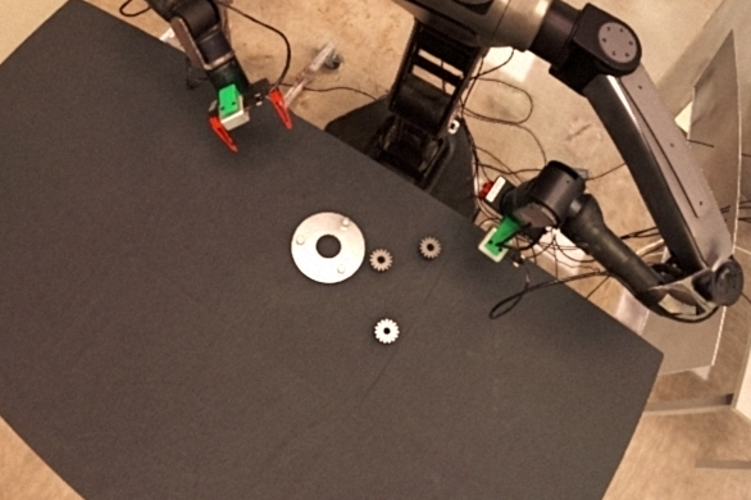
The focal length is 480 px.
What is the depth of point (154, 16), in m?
2.317
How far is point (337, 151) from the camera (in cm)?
98.8
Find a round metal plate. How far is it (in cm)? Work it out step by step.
Location: (317, 226)
Edge pixels: (292, 247), (363, 247)
Size in the image = 363 - 292 = 71 px
Physical size ≈ 13.6 cm
Depth = focal length * physical size / size in the image = 480 * 13.6 / 71 = 91.9 cm
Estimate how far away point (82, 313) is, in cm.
84.3
